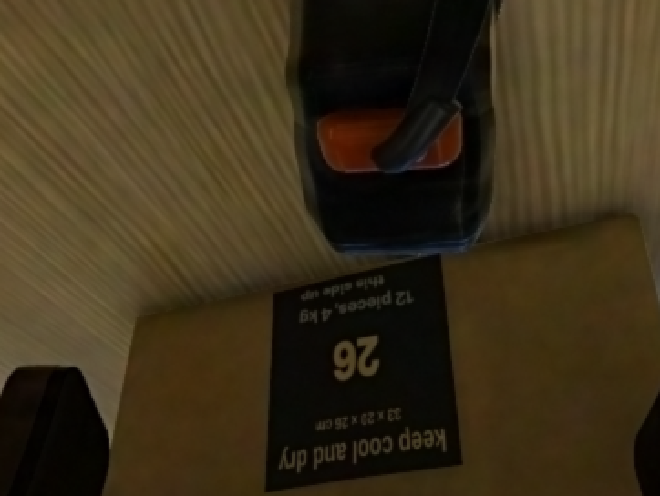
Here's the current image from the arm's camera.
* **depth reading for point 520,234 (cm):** 25.9
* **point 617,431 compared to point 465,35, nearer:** point 465,35
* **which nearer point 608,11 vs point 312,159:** point 312,159
